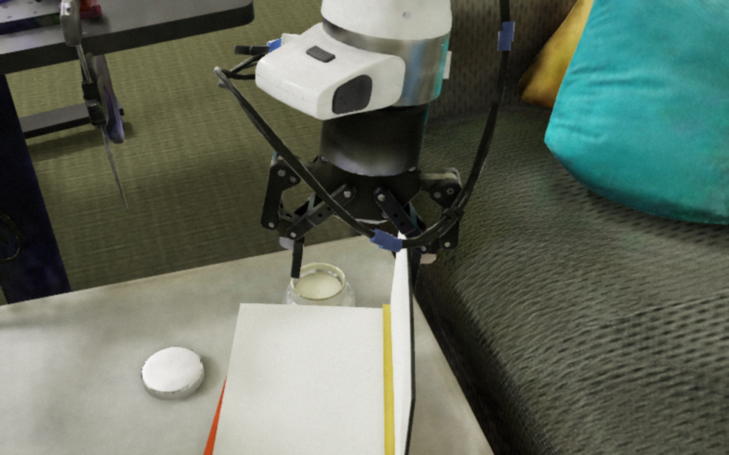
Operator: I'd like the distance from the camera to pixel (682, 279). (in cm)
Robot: 98.8
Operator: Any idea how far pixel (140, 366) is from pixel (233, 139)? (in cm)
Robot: 120.6
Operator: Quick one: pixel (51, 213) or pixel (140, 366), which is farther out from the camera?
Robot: pixel (51, 213)
